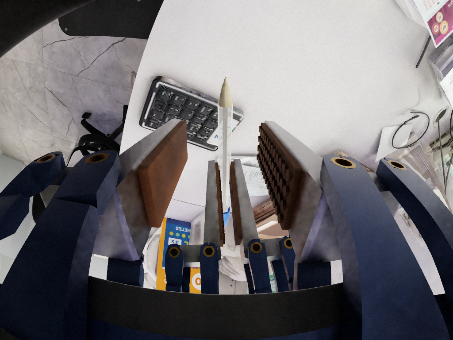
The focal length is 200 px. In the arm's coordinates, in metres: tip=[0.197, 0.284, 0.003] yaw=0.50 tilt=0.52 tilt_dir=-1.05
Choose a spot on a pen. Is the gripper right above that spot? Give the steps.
Pen: at (223, 114)
Spot straight below the gripper: (222, 126)
Gap right in the picture ≈ 0.000 m
Gap up in the picture ≈ 0.009 m
Picture right, in the arm's axes = (cos(yaw), sin(yaw)) = (cos(0.50), sin(0.50)) = (0.878, 0.479)
Picture up, in the arm's axes = (-sin(yaw), cos(yaw)) = (-0.479, 0.878)
Move = gap right · picture right + gap up · picture up = 0.000 · (0.878, 0.479) + 0.009 · (-0.479, 0.878) = (-0.004, 0.008) m
New position = tip + move = (0.197, 0.284) + (-0.004, 0.008) = (0.193, 0.292) m
Length of the move = √((-0.004)² + 0.008²) = 0.009 m
Lined up (within 0.02 m)? 0.009 < 0.02, so yes
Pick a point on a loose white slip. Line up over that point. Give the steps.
Loose white slip: at (386, 134)
Spot straight below the gripper: (222, 126)
Gap right in the picture ≈ 0.324 m
Gap up in the picture ≈ -0.139 m
Picture right, in the arm's axes = (cos(yaw), sin(yaw)) = (cos(0.50), sin(0.50)) = (0.878, 0.479)
Picture up, in the arm's axes = (-sin(yaw), cos(yaw)) = (-0.479, 0.878)
Move = gap right · picture right + gap up · picture up = 0.324 · (0.878, 0.479) + (-0.139) · (-0.479, 0.878) = (0.351, 0.033) m
New position = tip + move = (0.197, 0.284) + (0.351, 0.033) = (0.548, 0.317) m
Length of the move = √(0.351² + 0.033²) = 0.353 m
Lined up before the move (within 0.02 m)? 0.353 ≥ 0.02, so no
